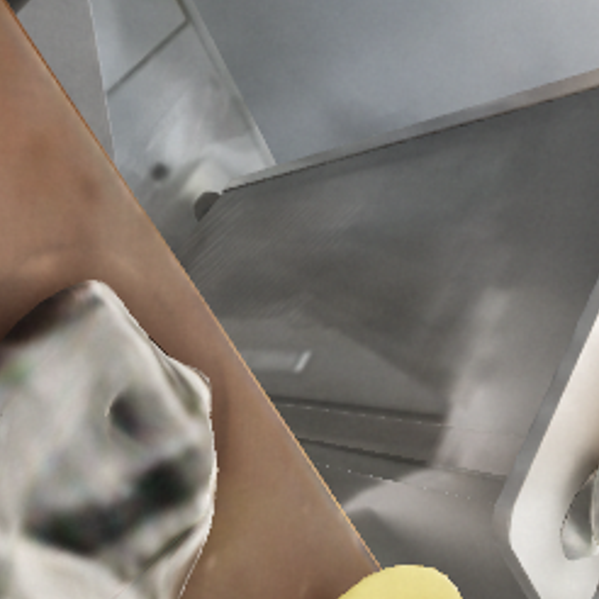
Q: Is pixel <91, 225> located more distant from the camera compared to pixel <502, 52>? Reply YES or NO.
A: NO
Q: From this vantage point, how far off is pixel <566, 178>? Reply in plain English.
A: 25.8 in or so.
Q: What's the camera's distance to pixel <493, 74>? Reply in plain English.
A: It's about 42.9 in away.
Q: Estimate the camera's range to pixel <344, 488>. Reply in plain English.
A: Pixel <344, 488> sits about 22.5 in away.
